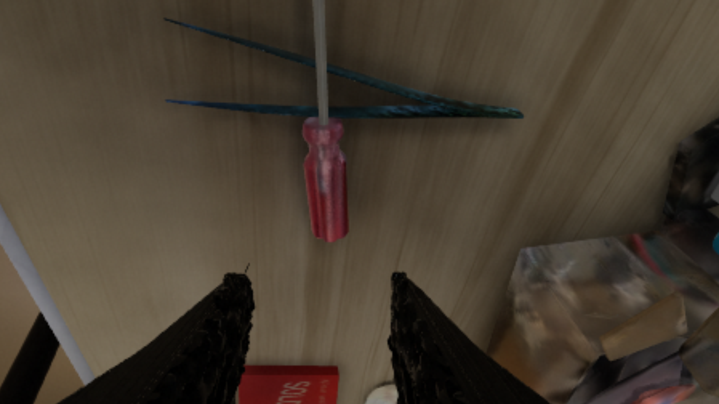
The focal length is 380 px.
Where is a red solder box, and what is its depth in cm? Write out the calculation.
Position in the image: (308, 399)
Opposite edges: (238, 394), (337, 394)
Size in the image = 337 - 238 = 99 px
Physical size ≈ 6.3 cm
Distance from the camera = focal length × physical size / size in the image = 380 × 6.3 / 99 = 24.2 cm
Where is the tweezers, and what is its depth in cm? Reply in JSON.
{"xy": [421, 113], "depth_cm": 13.0}
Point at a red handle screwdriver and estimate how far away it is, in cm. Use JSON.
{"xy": [325, 137], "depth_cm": 11.9}
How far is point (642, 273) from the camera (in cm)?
18.8
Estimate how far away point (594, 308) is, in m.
0.170
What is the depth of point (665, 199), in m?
0.198
